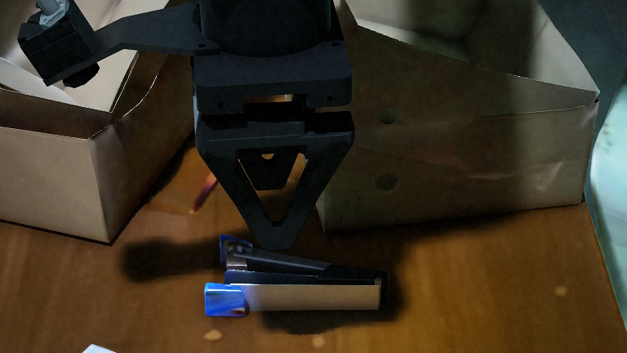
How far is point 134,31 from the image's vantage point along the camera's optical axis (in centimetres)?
55.8

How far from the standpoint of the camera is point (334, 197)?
0.708 metres

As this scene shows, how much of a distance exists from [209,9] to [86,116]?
16.2cm

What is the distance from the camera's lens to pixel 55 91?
2.403 feet

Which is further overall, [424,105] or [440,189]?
[440,189]

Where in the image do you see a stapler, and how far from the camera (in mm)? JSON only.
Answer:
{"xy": [282, 280], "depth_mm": 676}

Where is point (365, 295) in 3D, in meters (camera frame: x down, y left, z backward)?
(0.062, -0.027, -0.668)

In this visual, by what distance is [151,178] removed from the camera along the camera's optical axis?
75.1 cm

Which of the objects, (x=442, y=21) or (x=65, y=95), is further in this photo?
(x=442, y=21)

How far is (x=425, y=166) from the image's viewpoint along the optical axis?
2.315 ft

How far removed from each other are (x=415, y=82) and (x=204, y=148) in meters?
0.161

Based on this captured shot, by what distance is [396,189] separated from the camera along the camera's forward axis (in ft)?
2.337

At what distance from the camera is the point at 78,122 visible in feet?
2.254

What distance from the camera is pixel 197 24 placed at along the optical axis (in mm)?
563

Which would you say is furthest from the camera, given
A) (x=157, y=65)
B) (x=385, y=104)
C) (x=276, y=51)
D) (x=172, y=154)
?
(x=157, y=65)

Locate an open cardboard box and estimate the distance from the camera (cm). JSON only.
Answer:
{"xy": [537, 144], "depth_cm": 70.9}

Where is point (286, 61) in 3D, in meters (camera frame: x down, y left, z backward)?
(-0.048, 0.011, -0.539)

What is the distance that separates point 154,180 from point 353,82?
159 millimetres

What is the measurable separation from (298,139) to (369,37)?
0.118 metres
